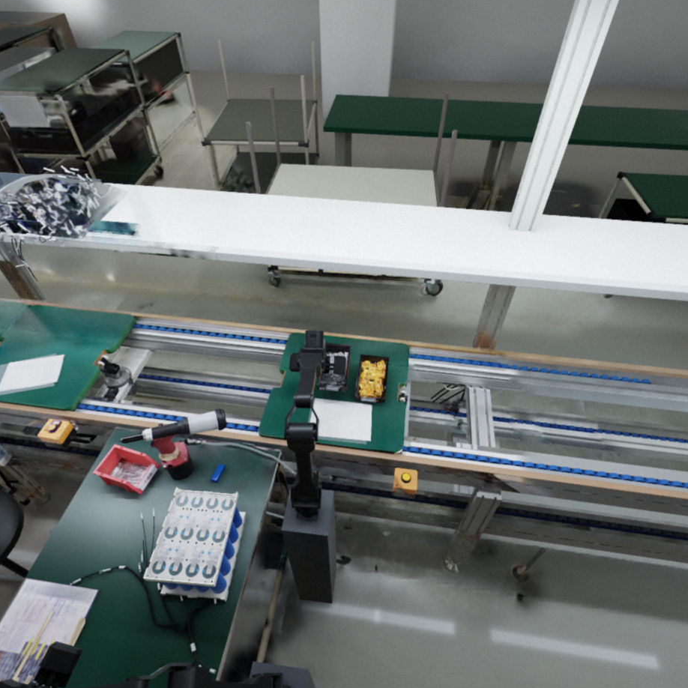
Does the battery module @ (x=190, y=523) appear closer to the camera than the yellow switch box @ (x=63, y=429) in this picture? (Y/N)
Y
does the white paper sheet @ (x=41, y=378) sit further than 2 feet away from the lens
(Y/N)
Y
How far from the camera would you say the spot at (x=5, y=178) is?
5.1 feet
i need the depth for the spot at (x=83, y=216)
4.5 feet
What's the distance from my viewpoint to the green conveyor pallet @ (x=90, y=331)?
6.0 feet
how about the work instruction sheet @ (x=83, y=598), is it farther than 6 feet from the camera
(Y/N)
N
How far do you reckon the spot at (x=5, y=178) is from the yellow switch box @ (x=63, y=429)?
3.0 feet
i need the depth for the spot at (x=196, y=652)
3.6 feet
